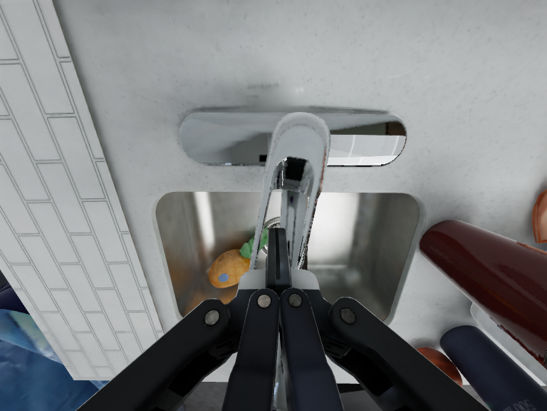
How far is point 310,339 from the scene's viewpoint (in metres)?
0.058

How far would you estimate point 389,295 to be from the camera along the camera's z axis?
1.104 feet

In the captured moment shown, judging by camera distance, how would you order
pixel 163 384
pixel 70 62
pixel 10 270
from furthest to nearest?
pixel 10 270
pixel 70 62
pixel 163 384

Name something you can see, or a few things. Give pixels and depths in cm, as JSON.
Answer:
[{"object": "chrome faucet", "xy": [300, 143], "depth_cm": 11.6}, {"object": "dark red tumbler", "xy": [472, 253], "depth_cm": 19.2}, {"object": "dark blue bottle", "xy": [512, 390], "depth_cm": 23.8}]

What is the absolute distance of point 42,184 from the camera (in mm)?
228

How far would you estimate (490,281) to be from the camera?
16.9 cm

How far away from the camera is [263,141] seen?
0.196m

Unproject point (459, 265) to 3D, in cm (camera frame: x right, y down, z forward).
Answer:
(20.6, 6.6, 19.8)

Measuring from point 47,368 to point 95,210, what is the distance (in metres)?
0.960

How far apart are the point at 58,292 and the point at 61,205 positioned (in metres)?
0.164

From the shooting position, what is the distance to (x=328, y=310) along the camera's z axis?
2.76 inches

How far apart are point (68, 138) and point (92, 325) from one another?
12.45 inches

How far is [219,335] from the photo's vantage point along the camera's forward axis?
6.0 cm

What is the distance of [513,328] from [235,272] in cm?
36.7

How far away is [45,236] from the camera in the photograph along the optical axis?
9.99 inches

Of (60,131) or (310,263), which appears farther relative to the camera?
(310,263)

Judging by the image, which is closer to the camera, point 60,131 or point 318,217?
point 60,131

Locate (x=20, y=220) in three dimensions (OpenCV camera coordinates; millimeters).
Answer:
(-346, 20, 245)
